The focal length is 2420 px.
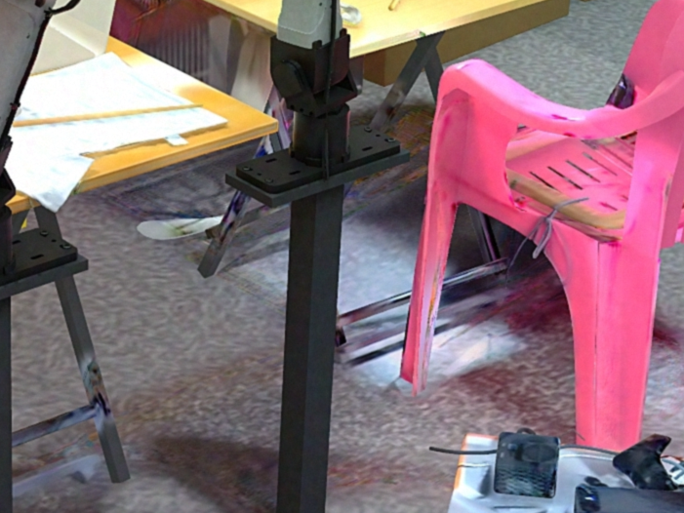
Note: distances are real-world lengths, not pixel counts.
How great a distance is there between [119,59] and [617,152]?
748 millimetres

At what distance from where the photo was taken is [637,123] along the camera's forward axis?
2926 millimetres

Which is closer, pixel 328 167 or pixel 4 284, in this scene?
pixel 4 284

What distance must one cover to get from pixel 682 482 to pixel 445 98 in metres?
0.631

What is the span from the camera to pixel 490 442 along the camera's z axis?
2841mm

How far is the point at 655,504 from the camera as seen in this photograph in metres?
2.694

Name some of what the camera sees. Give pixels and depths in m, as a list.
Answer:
- white cloth (31, 159): 2.750 m
- black power bank (650, 508): 2.687 m
- black power adapter (514, 462): 2.722 m
- pink chair (477, 141): 3.167 m

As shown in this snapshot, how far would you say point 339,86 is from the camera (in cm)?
273.3

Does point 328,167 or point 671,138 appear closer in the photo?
point 328,167

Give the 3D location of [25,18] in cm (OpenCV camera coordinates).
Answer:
(-29.8, -22.5, 228.3)

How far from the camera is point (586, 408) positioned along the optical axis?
3.157m

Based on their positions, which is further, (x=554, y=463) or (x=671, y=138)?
(x=671, y=138)

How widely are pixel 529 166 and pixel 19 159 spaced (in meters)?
0.820

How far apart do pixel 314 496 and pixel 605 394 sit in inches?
17.76

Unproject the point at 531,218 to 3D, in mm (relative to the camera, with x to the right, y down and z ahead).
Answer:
(246, -49, 3137)

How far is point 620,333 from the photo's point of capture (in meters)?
3.137

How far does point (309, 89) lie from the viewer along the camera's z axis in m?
2.669

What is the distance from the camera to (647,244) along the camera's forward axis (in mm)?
3053
